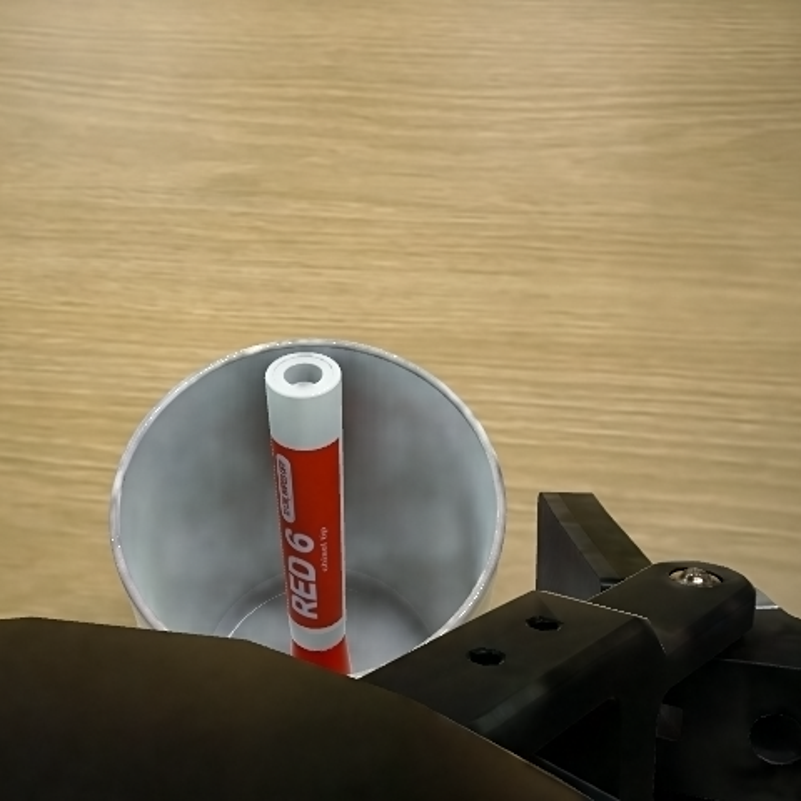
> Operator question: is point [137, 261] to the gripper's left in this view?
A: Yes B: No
A
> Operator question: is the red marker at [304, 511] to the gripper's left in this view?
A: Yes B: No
B
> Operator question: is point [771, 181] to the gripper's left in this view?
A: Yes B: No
B
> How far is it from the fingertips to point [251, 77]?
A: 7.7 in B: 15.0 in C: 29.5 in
B
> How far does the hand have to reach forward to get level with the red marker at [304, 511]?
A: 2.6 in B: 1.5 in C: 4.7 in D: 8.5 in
C
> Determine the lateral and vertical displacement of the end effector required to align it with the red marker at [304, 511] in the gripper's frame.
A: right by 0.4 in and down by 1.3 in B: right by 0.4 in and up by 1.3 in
A
